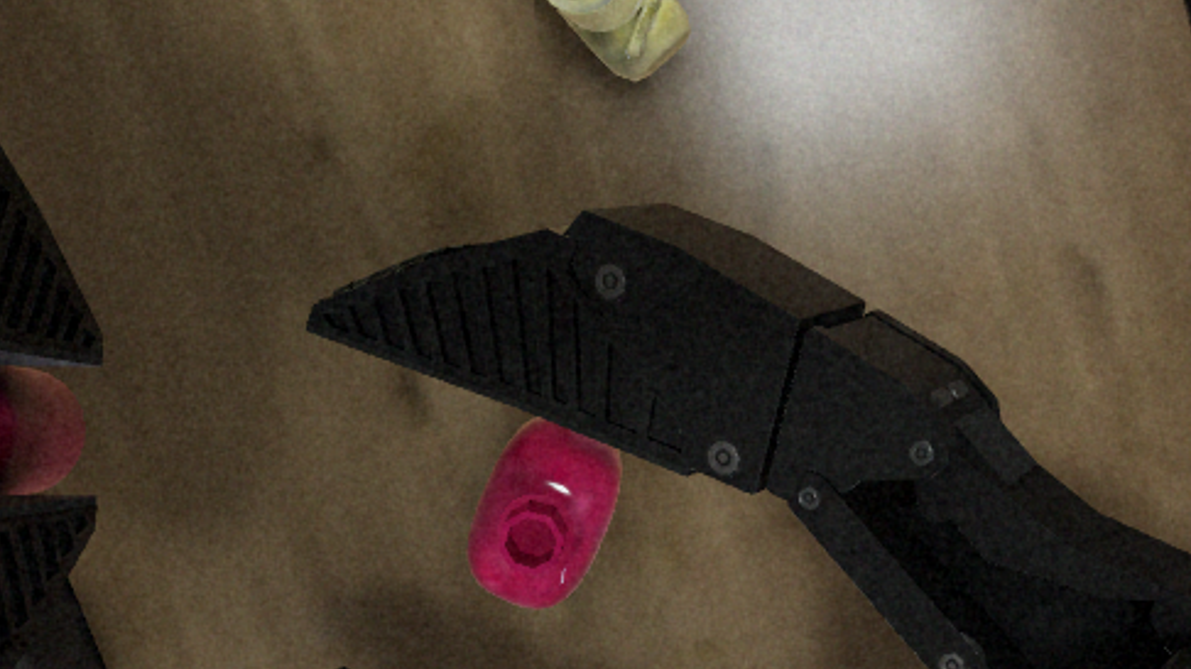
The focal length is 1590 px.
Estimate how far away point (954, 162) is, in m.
0.354
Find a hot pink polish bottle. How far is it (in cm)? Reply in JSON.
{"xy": [562, 501], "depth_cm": 33.1}
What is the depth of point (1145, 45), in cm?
34.8
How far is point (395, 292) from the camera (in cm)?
22.7
